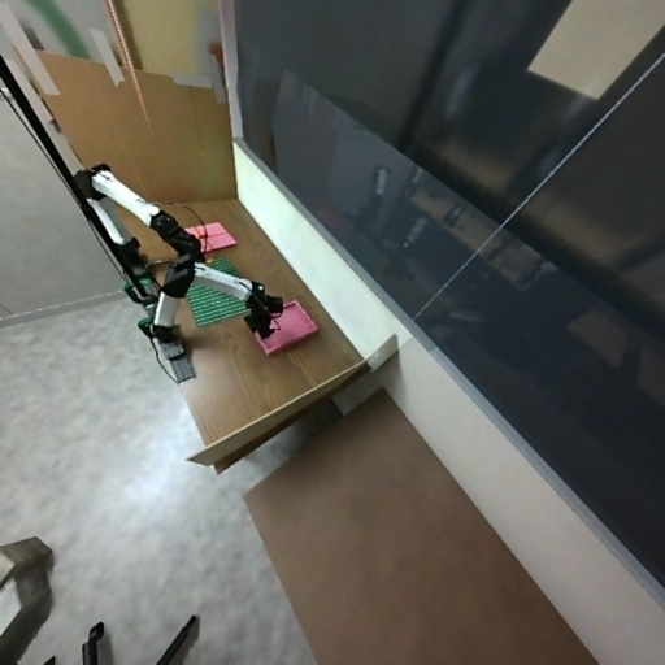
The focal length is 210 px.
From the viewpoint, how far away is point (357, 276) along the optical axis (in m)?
0.96

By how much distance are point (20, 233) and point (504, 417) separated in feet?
8.16

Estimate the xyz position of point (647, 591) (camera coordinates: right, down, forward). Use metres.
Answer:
(0.838, 0.690, 0.565)

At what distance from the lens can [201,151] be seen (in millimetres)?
1330

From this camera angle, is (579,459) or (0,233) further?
(0,233)

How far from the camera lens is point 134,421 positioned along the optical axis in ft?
4.45

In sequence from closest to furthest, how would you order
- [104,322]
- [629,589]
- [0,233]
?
[629,589] → [0,233] → [104,322]

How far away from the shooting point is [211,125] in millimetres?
1266

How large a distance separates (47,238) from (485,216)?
7.192 ft

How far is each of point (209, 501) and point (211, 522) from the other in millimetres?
99

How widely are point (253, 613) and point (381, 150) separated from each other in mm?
2131

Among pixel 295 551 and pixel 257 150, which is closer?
pixel 295 551

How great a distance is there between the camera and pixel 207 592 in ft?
3.51

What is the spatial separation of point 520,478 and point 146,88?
231.7cm

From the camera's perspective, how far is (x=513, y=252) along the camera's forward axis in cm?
53.9

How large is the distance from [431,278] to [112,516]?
1.94 metres

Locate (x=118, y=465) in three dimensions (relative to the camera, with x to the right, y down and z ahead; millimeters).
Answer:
(-1239, 772, 1231)

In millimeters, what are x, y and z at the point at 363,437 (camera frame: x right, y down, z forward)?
(137, 469, 952)

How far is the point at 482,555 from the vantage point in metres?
0.83

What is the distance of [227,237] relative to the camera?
137.9 cm

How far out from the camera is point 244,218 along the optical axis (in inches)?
61.24

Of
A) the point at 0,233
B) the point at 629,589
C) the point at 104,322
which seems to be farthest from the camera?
the point at 104,322

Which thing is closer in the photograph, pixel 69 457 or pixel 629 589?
pixel 629 589
